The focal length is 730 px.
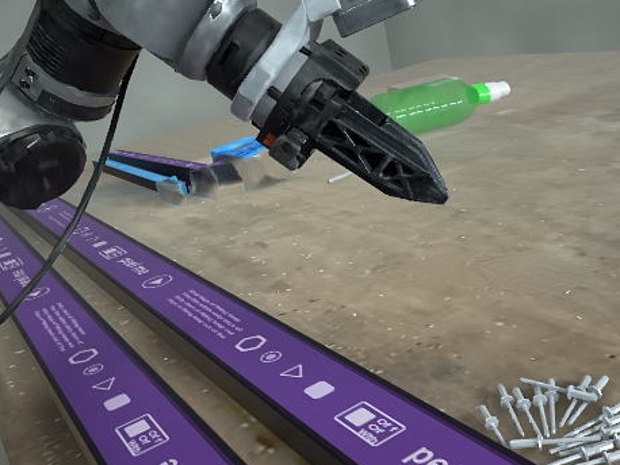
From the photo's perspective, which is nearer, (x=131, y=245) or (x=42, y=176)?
(x=42, y=176)

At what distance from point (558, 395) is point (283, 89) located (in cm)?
20.7

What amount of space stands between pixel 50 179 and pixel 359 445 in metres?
0.252

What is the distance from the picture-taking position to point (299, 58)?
14.43 inches

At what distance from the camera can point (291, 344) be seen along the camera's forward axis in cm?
44.5

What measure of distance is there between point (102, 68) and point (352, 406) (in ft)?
0.790

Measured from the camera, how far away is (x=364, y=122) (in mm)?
370

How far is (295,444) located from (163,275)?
28.2cm

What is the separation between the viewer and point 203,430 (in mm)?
374

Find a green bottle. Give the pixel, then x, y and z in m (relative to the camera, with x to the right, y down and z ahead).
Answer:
(458, 102), at (0.203, -0.179, 0.988)

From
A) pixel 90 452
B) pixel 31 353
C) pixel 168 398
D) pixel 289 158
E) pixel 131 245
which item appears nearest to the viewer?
pixel 289 158

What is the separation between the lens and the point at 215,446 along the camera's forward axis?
357 millimetres

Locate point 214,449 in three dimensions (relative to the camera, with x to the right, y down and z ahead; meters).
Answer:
(-0.046, 0.105, 0.355)

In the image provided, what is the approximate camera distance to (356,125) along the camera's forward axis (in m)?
0.371

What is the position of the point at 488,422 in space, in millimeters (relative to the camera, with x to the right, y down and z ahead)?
(87, 93, 356)

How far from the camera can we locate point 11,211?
3.593 ft

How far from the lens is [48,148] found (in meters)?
0.435

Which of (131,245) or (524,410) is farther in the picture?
(131,245)
